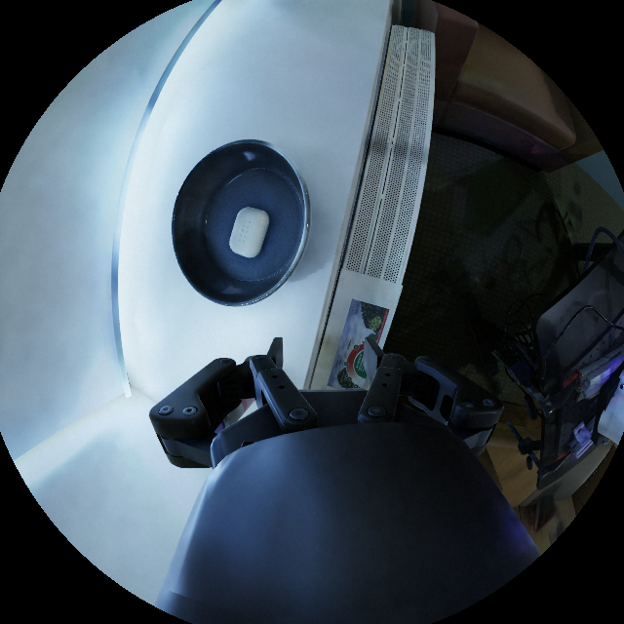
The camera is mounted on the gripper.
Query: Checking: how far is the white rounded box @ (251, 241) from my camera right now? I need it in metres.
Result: About 0.257 m.
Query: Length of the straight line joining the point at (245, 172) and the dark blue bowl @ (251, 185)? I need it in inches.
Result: About 0.8 in apart.
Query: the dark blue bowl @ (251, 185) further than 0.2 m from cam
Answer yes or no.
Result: yes
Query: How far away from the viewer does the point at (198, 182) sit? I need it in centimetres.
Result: Close to 23.3 cm.
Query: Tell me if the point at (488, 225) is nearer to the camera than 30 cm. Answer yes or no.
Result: no
